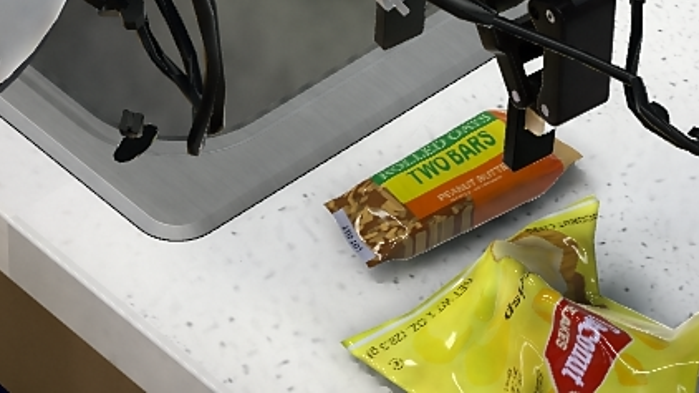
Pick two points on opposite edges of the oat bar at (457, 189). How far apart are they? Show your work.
Physical size ≈ 4.5 cm
Endpoints: (430, 142), (478, 225)
Size in the image = √((478 − 430)² + (225 − 142)²) = 96 px
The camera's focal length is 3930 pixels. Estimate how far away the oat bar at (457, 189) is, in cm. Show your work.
Distance from the camera = focal length × physical size / size in the image = 3930 × 4.5 / 96 = 184.2 cm
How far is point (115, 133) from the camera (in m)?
1.804
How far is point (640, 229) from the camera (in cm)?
176.8
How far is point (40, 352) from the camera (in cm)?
186.3
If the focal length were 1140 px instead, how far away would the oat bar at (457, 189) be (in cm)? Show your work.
Distance from the camera = focal length × physical size / size in the image = 1140 × 4.5 / 96 = 53.4 cm
